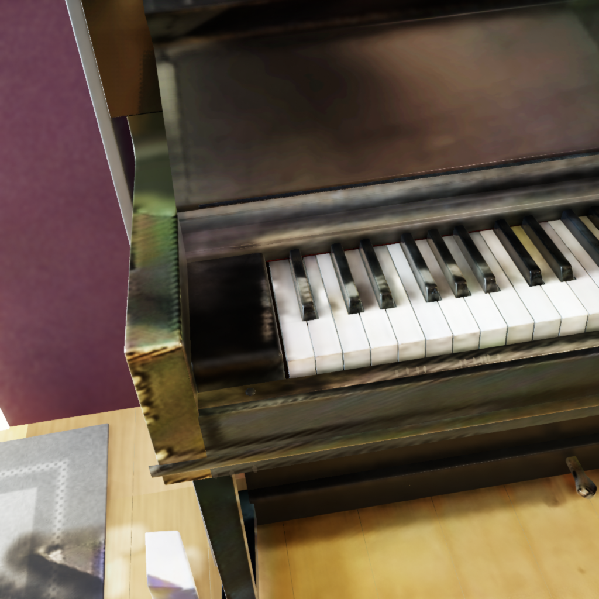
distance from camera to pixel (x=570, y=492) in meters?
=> ~1.37 metres
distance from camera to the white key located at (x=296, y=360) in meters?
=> ~0.62 metres
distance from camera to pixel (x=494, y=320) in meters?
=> ~0.64 metres
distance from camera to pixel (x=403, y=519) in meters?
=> ~1.35 metres
